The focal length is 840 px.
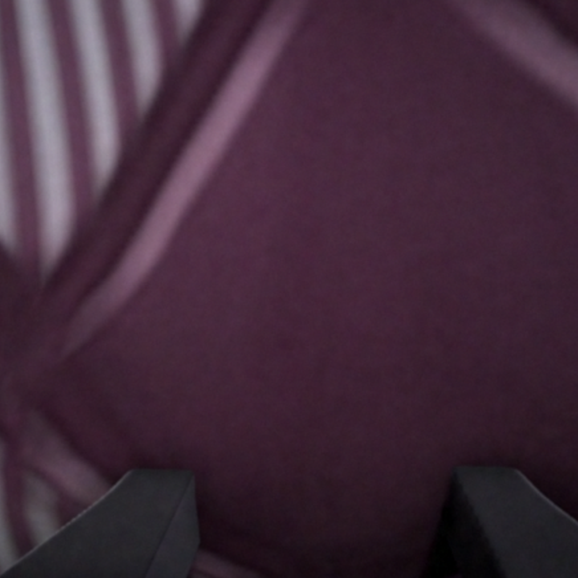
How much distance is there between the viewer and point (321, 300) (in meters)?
0.082

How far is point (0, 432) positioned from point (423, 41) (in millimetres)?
57

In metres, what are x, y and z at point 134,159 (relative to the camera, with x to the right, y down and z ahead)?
(-0.015, -0.013, 0.083)

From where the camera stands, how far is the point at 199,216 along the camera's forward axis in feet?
0.272

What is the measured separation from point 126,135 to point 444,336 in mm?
37

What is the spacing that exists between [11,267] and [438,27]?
1.88 inches

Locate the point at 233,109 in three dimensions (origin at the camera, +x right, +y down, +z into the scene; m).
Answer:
(-0.005, -0.018, 0.082)

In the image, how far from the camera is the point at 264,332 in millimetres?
83

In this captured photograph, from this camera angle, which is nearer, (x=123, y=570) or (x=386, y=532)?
(x=123, y=570)

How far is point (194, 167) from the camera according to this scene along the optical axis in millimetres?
83

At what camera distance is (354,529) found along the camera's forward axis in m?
0.091

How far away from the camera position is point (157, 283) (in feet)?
0.276

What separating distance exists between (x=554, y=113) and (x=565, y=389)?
0.087 feet

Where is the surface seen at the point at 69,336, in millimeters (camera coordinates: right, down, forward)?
(-22, 5, 85)

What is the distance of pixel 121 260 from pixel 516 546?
0.147 ft

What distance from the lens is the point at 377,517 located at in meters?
0.090

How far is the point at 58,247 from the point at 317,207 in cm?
2.6

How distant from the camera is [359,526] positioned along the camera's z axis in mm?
91

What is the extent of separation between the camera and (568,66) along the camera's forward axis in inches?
3.04
